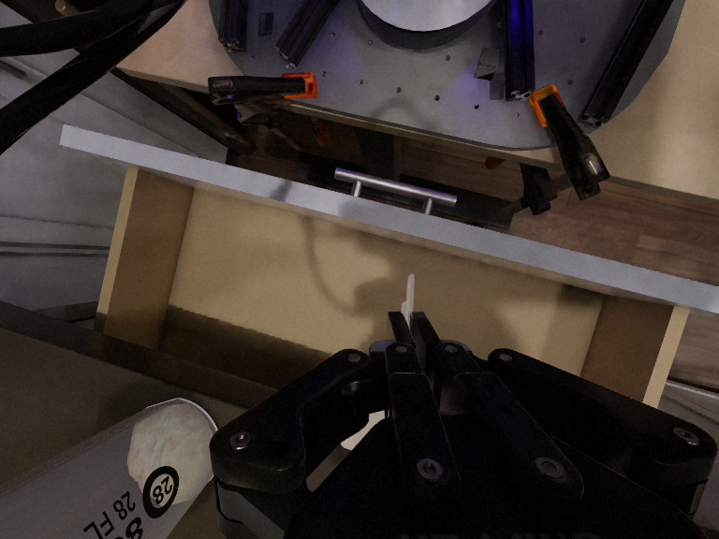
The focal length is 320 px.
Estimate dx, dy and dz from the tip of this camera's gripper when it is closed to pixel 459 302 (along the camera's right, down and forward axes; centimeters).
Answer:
(9.2, 0.8, 20.7)

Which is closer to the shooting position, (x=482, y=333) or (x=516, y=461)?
(x=516, y=461)

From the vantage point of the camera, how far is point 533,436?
7.6 cm

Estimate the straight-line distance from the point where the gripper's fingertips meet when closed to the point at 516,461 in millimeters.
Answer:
101

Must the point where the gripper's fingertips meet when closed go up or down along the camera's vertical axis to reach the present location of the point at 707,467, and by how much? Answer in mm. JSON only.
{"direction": "down", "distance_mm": 17}

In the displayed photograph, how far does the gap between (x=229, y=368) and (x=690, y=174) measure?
1.784 feet

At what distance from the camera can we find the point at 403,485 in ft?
0.222

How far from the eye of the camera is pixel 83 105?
57.5 centimetres

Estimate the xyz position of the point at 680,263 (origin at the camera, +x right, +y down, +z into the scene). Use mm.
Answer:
(1028, -20, 1032)

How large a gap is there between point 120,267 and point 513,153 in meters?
0.420

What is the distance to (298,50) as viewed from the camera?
0.324 metres

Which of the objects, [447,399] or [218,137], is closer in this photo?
[447,399]

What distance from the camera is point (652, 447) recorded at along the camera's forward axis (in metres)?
0.078

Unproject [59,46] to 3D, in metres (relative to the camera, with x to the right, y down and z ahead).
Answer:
(-0.066, -0.049, 0.071)

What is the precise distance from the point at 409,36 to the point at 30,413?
45.5 centimetres

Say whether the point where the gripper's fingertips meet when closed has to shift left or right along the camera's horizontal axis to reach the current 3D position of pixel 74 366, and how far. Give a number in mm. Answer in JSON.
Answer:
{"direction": "left", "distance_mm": 240}

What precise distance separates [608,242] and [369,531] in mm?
1292

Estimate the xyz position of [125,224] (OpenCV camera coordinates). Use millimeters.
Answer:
(-235, -46, 325)

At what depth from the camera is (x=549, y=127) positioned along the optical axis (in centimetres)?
30.6

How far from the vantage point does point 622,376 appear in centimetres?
30.3

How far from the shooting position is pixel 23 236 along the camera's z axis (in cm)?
53.9

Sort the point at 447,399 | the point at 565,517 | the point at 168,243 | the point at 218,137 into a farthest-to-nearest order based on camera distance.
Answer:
the point at 218,137, the point at 168,243, the point at 447,399, the point at 565,517

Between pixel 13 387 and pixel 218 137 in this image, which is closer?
pixel 13 387

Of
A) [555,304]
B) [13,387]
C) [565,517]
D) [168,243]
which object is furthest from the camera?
[168,243]

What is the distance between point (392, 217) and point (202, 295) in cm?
28.6

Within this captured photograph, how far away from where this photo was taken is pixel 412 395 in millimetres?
89

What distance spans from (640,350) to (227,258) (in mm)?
444
